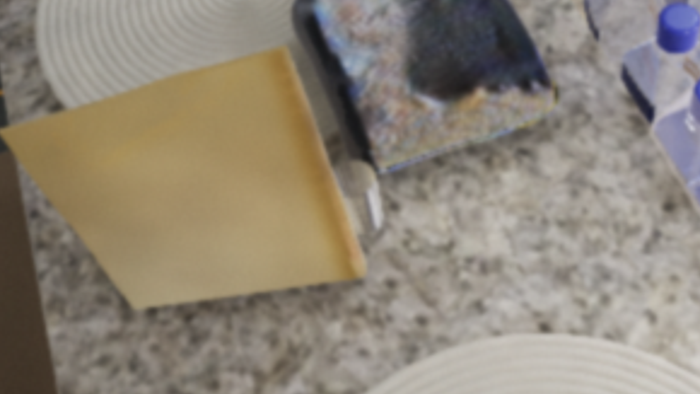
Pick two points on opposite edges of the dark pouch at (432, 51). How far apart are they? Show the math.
Actual span ≈ 15.9 cm
Edges: (321, 89), (523, 21)
Apparent span = sqrt((523 - 321)^2 + (89 - 21)^2) = 213 px
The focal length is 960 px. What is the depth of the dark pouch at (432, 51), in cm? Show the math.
Depth = focal length * actual span / apparent span = 960 * 15.9 / 213 = 71.7 cm
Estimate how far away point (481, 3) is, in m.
0.724
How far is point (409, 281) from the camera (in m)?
0.669
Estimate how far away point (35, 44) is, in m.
0.807
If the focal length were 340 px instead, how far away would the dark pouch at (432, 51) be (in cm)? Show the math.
Depth = focal length * actual span / apparent span = 340 * 15.9 / 213 = 25.4 cm
